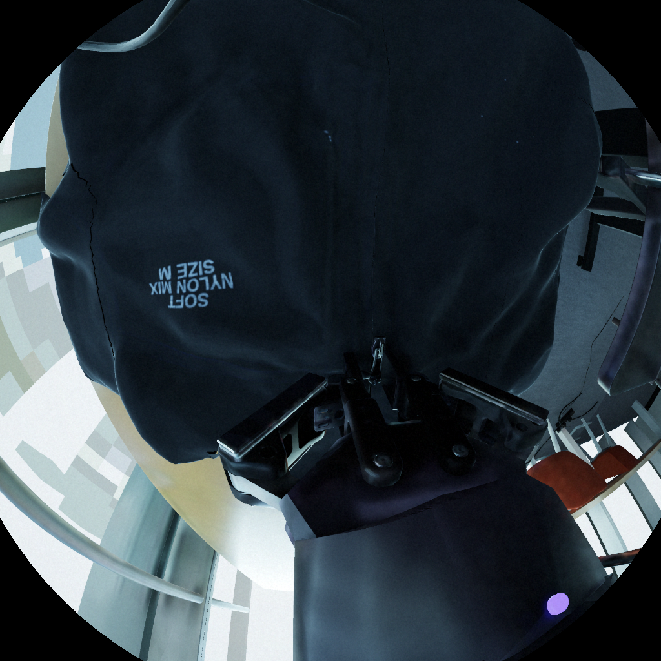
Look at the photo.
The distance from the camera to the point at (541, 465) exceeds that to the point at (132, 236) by 94.1 cm.
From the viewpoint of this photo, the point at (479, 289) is 15.3 cm away.
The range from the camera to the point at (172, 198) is 11.3 cm.
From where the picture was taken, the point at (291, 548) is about 43.0 cm away.
